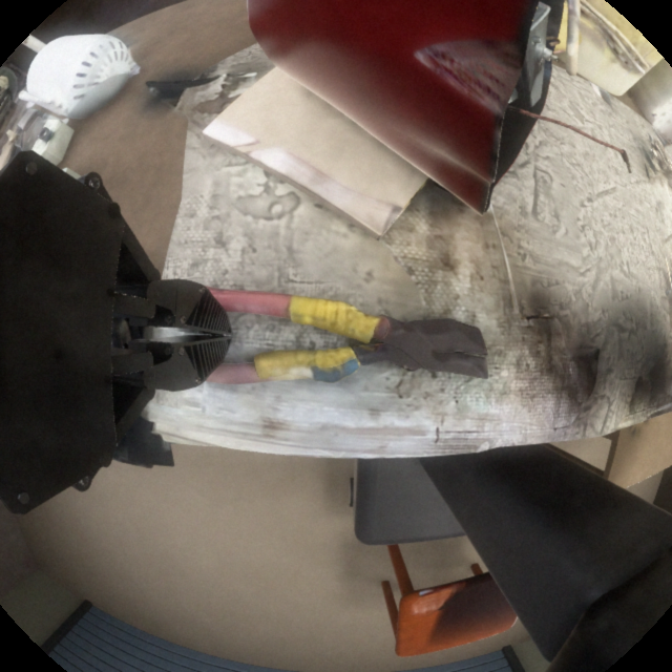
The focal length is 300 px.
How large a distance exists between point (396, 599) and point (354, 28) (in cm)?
154.1

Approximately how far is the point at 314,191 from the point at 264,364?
11.2 centimetres

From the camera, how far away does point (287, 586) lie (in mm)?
919

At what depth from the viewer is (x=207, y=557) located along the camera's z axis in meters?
0.922

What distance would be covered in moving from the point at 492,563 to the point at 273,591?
114.5 centimetres

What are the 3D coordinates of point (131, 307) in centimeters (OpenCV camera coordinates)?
(-7.3, -1.0, 8.9)

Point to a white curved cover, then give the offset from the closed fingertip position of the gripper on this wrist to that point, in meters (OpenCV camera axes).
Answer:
(90,107), offset (-0.189, -0.248, -0.006)

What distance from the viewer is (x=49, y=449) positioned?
4.3 cm

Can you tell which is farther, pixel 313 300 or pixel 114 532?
pixel 114 532

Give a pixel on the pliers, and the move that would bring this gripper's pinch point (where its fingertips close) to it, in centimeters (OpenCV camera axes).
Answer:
[405, 338], offset (11.9, 0.2, -0.5)

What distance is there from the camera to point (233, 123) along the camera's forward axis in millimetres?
174

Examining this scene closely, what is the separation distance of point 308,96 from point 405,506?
0.815 metres

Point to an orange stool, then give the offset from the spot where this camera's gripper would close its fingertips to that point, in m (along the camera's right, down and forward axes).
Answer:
(475,597), offset (0.455, 0.711, 0.338)

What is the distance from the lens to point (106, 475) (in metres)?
0.926

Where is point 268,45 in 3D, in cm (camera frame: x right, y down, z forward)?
(-3.9, -16.8, 11.0)

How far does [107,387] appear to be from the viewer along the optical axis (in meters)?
0.066

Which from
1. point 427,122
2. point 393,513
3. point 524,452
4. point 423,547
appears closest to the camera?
point 427,122

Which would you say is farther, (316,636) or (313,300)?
(316,636)

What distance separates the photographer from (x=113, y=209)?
2.43 inches

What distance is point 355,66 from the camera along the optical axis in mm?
89
